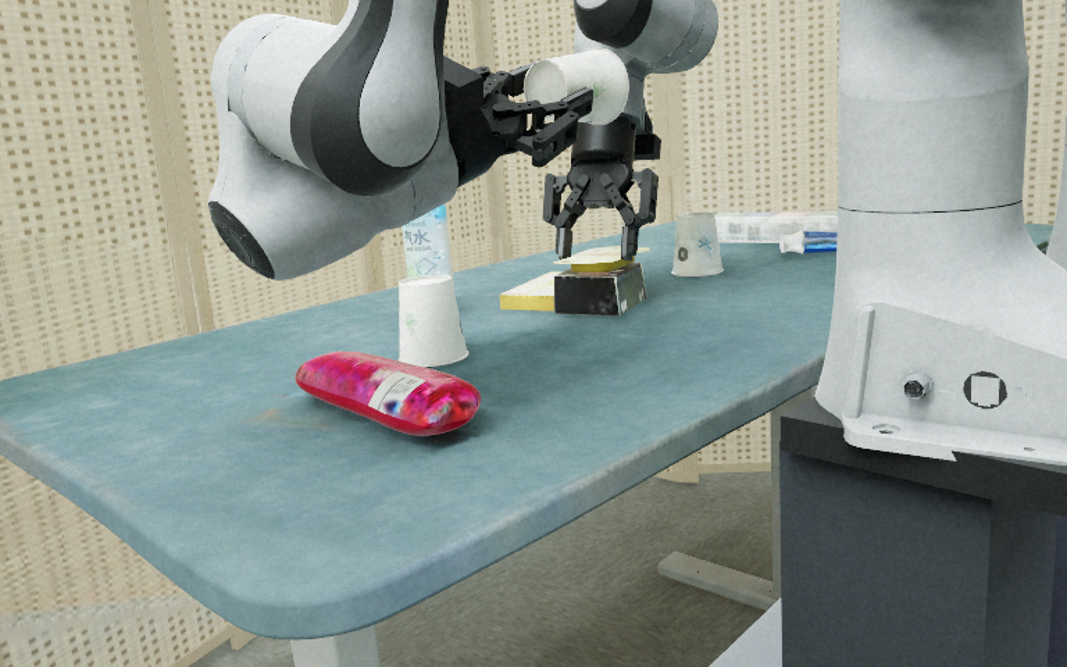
What's the white paper cup at pixel (696, 245)'s width?
6.0 cm wide.
How far away does the white paper cup at pixel (696, 245) sit from the point where this was shot?
Approximately 120.2 cm.
Need depth of the red snack packet at pixel (379, 382) from the camera.
69.5 cm, roughly.
How far off is the yellow flat snack pack at pixel (591, 264) from whoever took this picture?
That's 101.9 cm.
